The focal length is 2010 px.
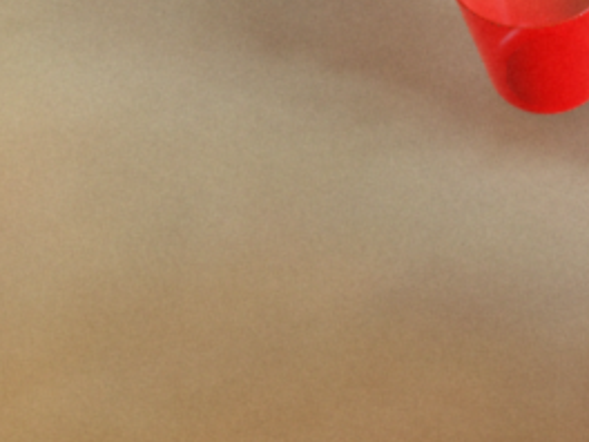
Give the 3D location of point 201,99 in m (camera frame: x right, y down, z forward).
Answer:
(-0.044, -0.058, 0.956)

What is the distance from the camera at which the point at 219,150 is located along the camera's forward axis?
93.8 centimetres

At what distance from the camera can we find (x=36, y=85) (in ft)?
3.213

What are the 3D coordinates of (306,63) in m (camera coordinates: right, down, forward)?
(0.006, -0.075, 0.955)

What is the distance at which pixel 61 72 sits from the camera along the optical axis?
3.218 feet

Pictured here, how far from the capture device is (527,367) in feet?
2.782

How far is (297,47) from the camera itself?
96.1cm

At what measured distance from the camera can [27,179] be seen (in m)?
0.950

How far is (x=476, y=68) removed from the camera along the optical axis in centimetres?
93.5

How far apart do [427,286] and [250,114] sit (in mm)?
130

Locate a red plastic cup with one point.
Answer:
(512, 10)

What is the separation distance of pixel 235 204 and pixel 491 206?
0.118m

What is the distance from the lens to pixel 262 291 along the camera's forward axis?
2.930 ft
